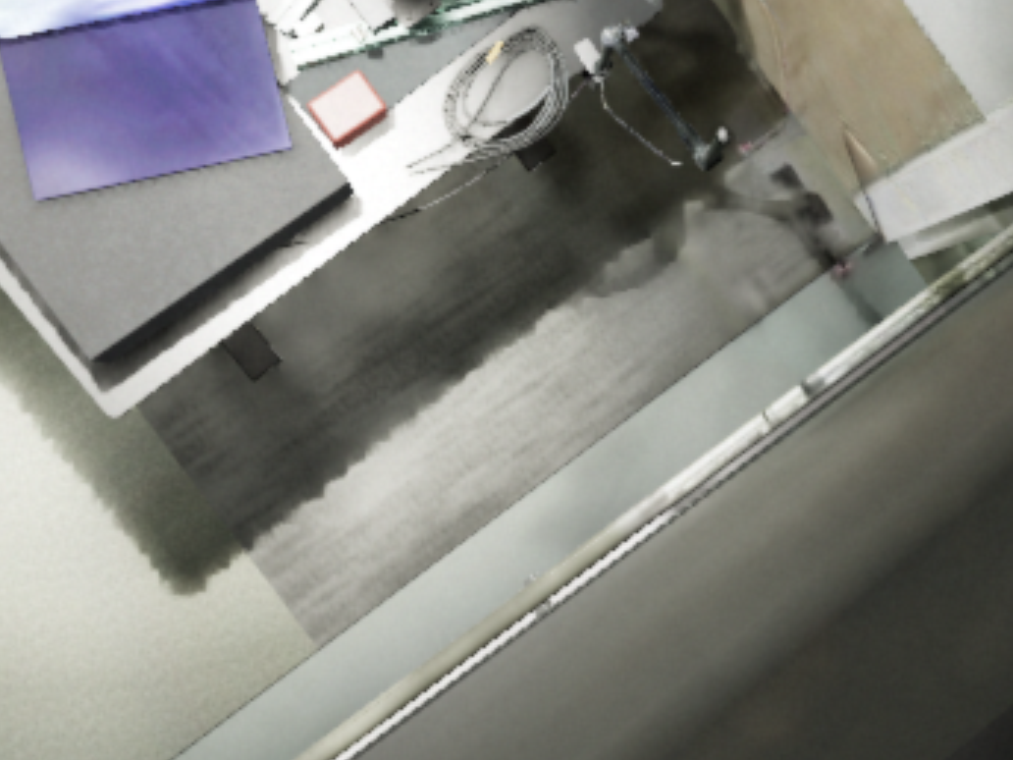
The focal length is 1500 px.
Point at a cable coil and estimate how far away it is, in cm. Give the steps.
Location: (452, 101)
Edge pixels: (459, 68), (505, 152)
Apparent span = √((505 - 459)² + (152 - 68)²) = 96 px
Real span ≈ 14.9 cm
Depth = focal length × real span / apparent span = 1500 × 14.9 / 96 = 232.8 cm
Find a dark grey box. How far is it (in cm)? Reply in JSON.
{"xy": [110, 263], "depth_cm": 211.6}
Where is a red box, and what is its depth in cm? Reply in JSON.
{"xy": [348, 119], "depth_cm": 223.0}
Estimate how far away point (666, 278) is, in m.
3.30
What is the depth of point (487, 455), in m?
3.21
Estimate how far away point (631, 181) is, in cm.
329.3
